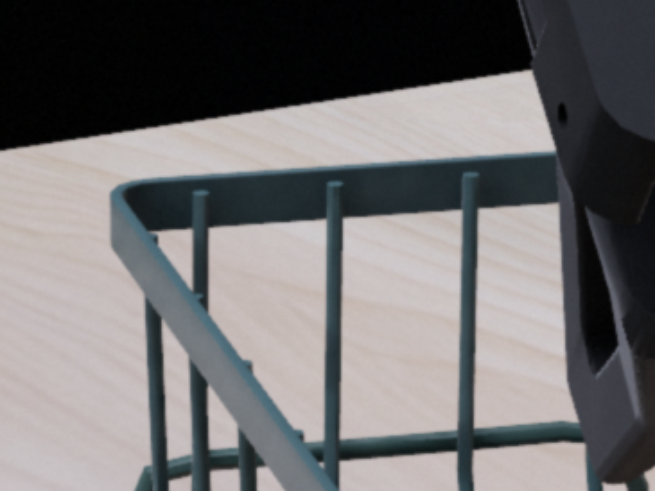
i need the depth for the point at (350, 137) approximately 116.5 cm
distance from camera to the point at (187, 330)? approximately 75.6 cm
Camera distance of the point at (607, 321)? approximately 57.5 cm
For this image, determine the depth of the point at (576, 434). approximately 83.7 cm
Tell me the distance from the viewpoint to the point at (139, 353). approximately 103.5 cm
